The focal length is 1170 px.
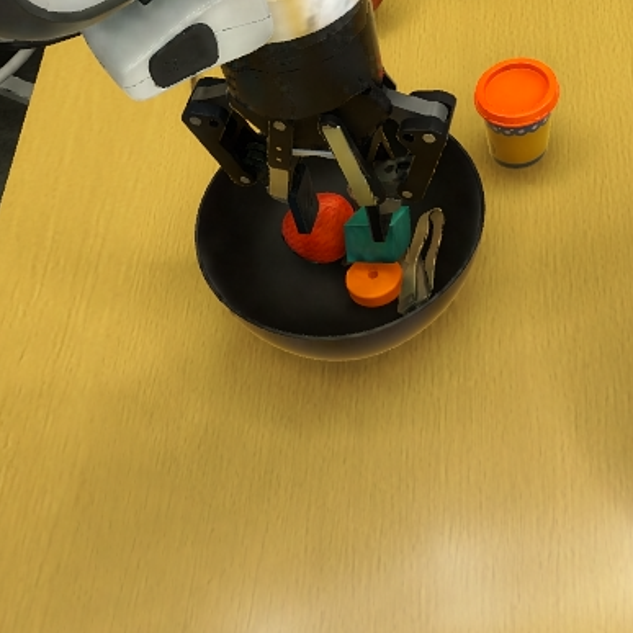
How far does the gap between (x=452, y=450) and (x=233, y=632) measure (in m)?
0.15

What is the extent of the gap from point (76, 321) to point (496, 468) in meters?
0.29

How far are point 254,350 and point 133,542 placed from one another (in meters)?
0.14

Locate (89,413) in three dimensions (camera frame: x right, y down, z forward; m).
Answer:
(-0.139, 0.059, 0.712)

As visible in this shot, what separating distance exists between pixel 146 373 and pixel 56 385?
0.192ft

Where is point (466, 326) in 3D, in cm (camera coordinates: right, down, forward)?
(8.9, 0.6, 69.6)

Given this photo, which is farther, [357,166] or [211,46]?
[357,166]

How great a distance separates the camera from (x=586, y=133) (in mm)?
759

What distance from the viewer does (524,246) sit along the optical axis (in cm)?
72.0

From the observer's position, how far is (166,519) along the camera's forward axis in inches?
26.11

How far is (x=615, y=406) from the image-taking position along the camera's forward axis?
2.135 feet

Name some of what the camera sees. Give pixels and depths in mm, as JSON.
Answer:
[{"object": "orange lidded play dough tub", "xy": [525, 152], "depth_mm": 738}, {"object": "orange disc", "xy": [380, 280], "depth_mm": 705}]

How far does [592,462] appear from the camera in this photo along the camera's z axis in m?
0.64

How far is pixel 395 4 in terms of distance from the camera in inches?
33.87

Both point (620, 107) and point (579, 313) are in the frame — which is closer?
point (579, 313)

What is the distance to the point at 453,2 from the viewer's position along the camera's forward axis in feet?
2.79

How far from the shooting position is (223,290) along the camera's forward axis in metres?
0.69

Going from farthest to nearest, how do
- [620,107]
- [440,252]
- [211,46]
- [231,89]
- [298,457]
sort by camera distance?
1. [620,107]
2. [440,252]
3. [298,457]
4. [231,89]
5. [211,46]
